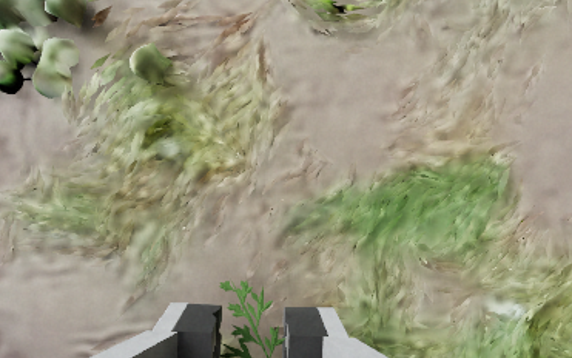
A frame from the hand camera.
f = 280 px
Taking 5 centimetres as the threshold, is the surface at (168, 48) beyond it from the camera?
yep
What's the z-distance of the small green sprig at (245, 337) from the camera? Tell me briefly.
Around 8.3 centimetres.
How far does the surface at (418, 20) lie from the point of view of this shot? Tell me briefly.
I'd estimate 10.7 centimetres.
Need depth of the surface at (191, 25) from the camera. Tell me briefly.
It's roughly 10.0 centimetres from the lens.
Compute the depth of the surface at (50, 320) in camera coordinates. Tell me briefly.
I'd say 10.1 centimetres.
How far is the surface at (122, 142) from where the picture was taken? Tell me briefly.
About 9.7 centimetres from the camera.
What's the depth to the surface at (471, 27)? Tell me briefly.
That's 10.9 centimetres.
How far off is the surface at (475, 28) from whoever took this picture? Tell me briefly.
Estimated at 10.9 centimetres.
